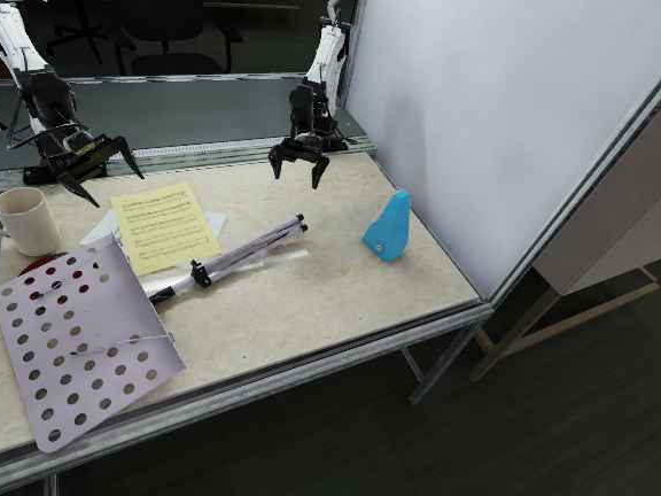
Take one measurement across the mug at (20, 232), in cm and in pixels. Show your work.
Real span ≈ 14.9 cm
Opposite edges: (4, 192), (30, 255)
Apparent span = √((30 − 4)² + (255 − 192)²) = 68 px
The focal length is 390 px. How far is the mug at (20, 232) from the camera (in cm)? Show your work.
Depth = focal length × real span ÷ apparent span = 390 × 14.9 ÷ 68 = 85.5 cm
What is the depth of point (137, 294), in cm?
82.6
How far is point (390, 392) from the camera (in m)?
1.640
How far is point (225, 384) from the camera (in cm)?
83.6
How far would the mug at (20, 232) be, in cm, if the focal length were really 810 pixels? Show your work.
Depth = focal length × real span ÷ apparent span = 810 × 14.9 ÷ 68 = 177.5 cm
